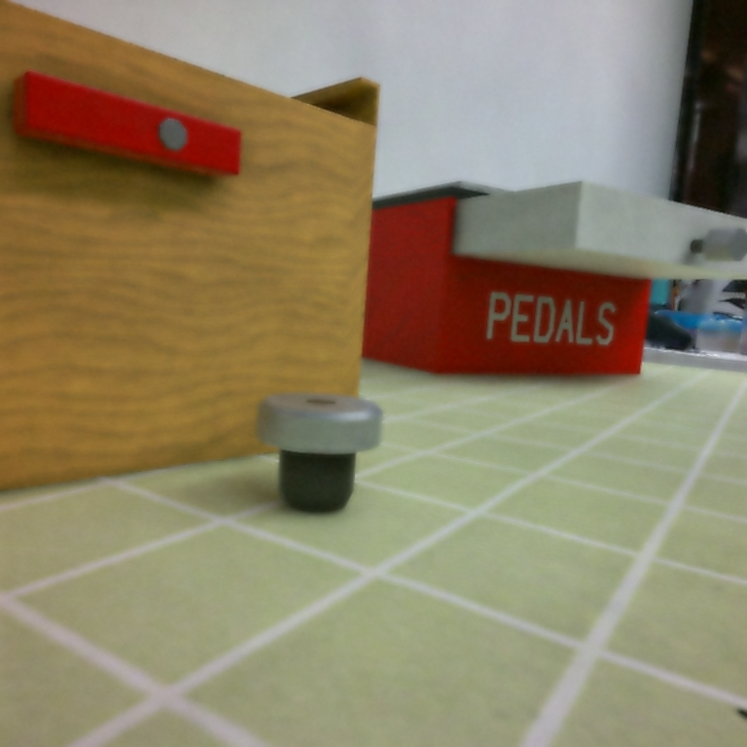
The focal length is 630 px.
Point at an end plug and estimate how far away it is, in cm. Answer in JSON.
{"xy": [316, 452], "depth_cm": 13.7}
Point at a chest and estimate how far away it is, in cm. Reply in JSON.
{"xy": [477, 247], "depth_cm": 43.2}
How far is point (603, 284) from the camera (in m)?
0.541
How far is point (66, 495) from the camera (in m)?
0.147
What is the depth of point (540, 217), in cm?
38.2
